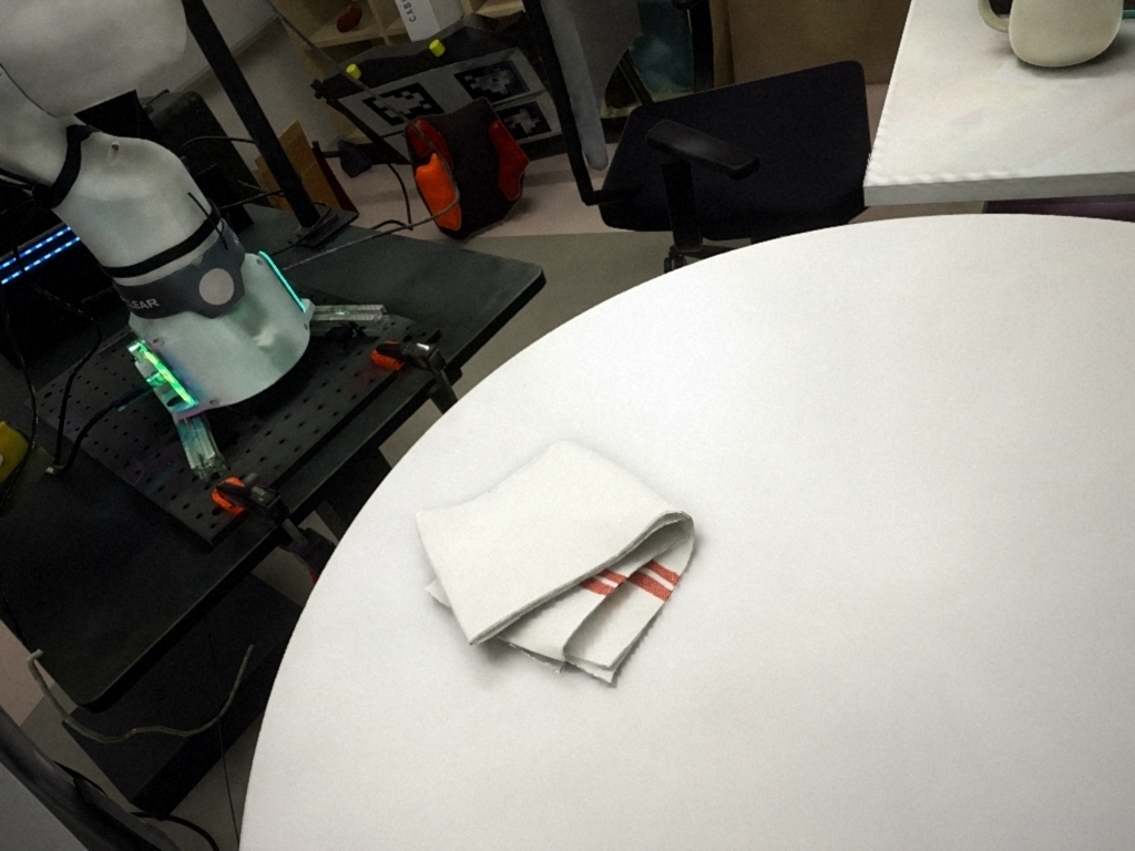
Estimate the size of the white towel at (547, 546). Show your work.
True size ≈ 17.3 cm
Edge pixels: (483, 641), (608, 458)
Size in pixels = √((608 − 483)² + (641 − 458)²) = 222 px
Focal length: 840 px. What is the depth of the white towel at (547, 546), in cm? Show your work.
Depth = focal length × true size ÷ size in pixels = 840 × 17.3 ÷ 222 = 65.5 cm
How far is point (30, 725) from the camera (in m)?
1.69
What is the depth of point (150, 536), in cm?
78.9
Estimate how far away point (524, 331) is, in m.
2.15
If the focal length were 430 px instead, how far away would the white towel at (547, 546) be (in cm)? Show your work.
Depth = focal length × true size ÷ size in pixels = 430 × 17.3 ÷ 222 = 33.5 cm
